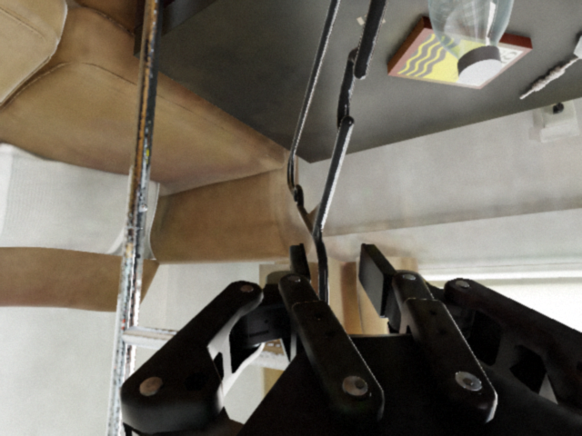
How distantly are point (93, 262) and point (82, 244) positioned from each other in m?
0.16

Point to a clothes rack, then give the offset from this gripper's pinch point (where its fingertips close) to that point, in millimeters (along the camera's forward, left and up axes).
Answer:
[139, 185], offset (218, 206, 62)

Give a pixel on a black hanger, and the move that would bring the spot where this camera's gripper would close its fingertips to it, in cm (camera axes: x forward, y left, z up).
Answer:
(344, 124), offset (-1.0, -0.5, 7.0)

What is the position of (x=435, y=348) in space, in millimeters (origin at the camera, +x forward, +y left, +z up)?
(83, -37, -34)

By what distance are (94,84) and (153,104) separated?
10.50 inches

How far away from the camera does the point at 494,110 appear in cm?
68.8

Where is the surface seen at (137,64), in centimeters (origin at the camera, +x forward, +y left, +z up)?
(62.3, 29.7, 29.7)

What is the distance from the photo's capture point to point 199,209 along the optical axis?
47.17 inches

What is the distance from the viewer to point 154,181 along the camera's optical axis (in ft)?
3.67

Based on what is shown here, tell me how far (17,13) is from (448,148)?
45.84 inches

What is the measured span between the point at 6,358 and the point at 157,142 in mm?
1185

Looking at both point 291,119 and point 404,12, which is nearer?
point 404,12

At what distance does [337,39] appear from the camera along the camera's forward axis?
0.48 metres

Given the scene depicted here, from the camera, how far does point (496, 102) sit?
25.88 inches

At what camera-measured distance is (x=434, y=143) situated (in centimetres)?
116.8

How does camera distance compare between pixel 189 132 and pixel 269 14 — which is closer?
pixel 269 14

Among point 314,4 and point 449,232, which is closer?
point 314,4

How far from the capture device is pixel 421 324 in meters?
0.09

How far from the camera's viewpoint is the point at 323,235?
136.7 cm
